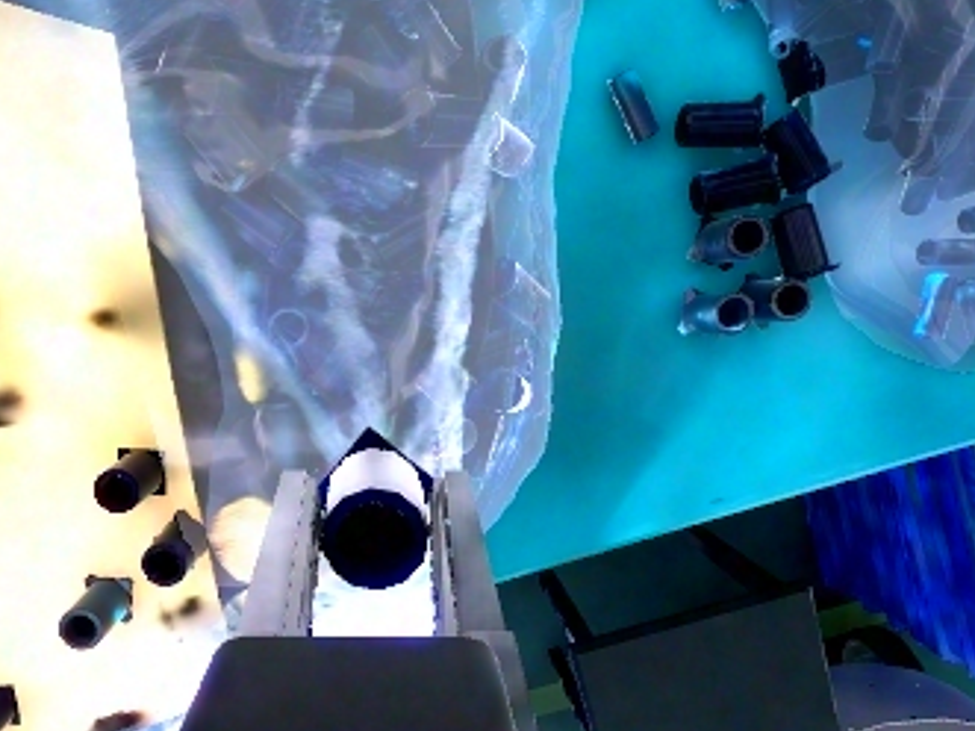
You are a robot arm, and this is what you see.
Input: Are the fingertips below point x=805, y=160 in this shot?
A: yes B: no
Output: A
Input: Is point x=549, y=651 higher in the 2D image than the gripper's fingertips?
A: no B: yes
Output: A
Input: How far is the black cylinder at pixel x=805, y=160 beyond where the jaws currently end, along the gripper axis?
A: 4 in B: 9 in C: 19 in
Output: B
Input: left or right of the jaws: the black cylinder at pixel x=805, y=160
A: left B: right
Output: B
